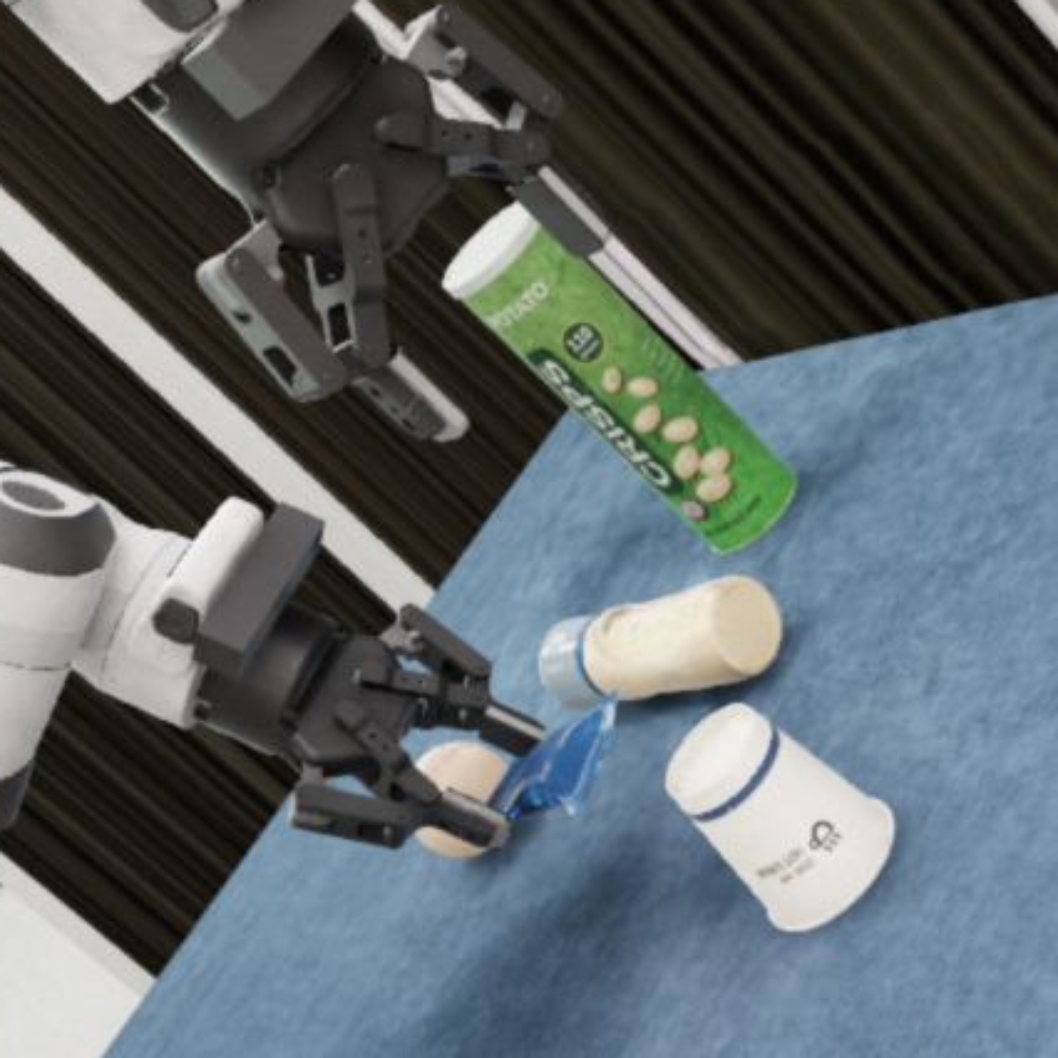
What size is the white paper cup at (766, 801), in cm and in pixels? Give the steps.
Actual size ≈ 10.7 cm
Opposite edges: (693, 728), (861, 896)
Apparent size = √((861 − 693)² + (896 − 728)²) = 238 px
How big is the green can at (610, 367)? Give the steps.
Actual size ≈ 22.4 cm
Opposite edges: (509, 266), (772, 528)
Apparent size = √((772 − 509)² + (528 − 266)²) = 371 px
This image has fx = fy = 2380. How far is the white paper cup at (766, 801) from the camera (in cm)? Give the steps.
Depth = focal length × actual size ÷ apparent size = 2380 × 10.7 ÷ 238 = 107.0 cm
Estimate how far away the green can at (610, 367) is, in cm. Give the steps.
Depth = focal length × actual size ÷ apparent size = 2380 × 22.4 ÷ 371 = 143.7 cm
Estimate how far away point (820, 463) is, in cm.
142.1
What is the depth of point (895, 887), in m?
1.049
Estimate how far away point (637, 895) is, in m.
1.204
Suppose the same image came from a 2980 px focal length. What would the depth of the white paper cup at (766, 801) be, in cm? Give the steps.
Depth = focal length × actual size ÷ apparent size = 2980 × 10.7 ÷ 238 = 134.0 cm
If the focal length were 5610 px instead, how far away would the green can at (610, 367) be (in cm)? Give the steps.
Depth = focal length × actual size ÷ apparent size = 5610 × 22.4 ÷ 371 = 338.7 cm
